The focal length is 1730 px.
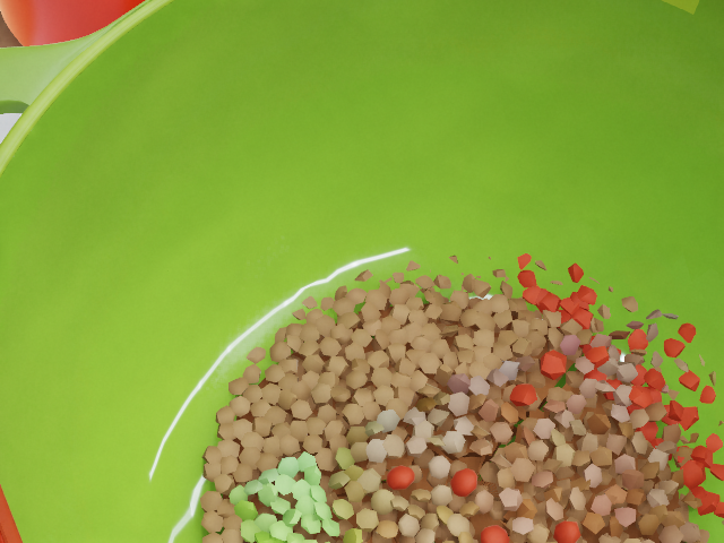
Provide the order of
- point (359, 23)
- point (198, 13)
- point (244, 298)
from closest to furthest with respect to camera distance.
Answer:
point (198, 13) < point (359, 23) < point (244, 298)

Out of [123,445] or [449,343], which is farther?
[449,343]

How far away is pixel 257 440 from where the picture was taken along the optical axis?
356mm

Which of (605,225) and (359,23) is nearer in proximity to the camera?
(359,23)

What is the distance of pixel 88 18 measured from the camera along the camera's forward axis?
369 mm

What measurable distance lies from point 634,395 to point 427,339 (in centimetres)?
4.5

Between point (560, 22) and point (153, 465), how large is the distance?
0.121 meters

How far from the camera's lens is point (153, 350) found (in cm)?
35.3

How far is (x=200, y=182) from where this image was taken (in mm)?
351

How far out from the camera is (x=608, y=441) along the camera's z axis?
0.359m

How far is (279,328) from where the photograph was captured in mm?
368

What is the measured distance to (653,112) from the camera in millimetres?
352

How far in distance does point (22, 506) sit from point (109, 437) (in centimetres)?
3.1

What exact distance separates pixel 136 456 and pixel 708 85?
0.445 feet

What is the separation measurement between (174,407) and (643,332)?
0.330ft

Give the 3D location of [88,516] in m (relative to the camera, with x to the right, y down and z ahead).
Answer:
(-0.053, 0.047, 0.334)

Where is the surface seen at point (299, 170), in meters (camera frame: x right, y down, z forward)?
(-0.013, -0.021, 0.362)

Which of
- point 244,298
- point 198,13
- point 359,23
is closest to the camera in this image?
point 198,13

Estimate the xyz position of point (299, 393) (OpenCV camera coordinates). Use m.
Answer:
(-0.013, 0.025, 0.360)

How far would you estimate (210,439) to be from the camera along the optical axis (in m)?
0.358

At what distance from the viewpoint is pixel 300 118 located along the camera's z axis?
13.99 inches

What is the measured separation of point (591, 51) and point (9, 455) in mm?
139

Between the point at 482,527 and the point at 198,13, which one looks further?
the point at 482,527
